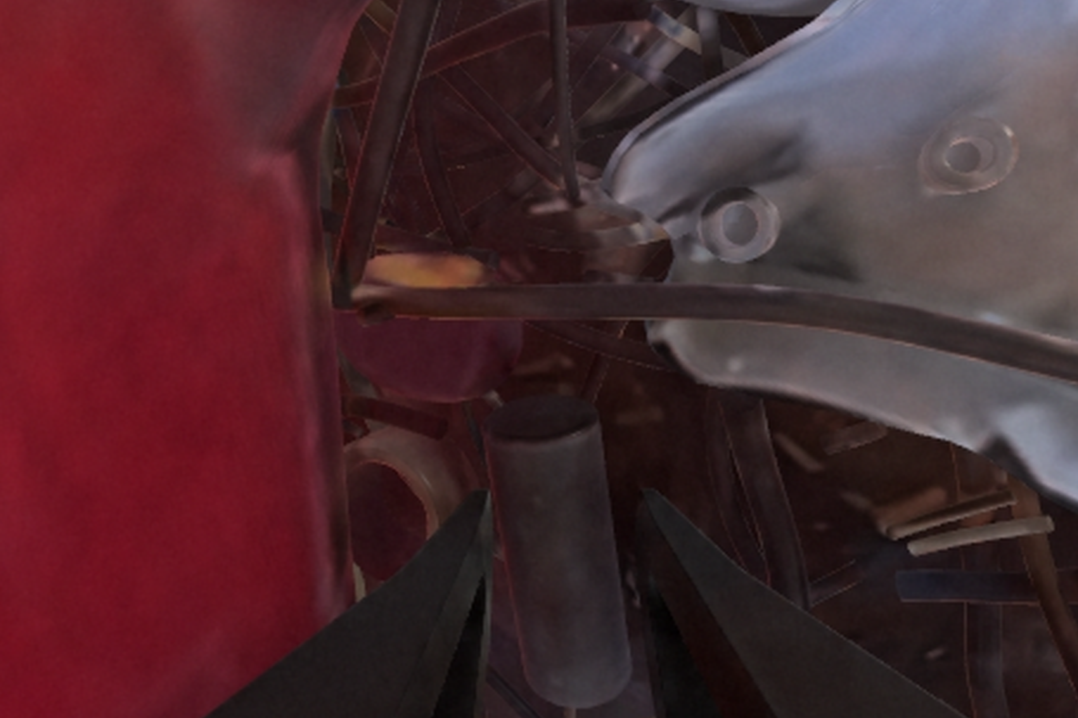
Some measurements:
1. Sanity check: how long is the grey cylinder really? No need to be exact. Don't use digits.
Six centimetres.
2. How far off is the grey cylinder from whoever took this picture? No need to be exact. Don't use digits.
Eleven centimetres.
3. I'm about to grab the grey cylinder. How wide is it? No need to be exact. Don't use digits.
Two centimetres.
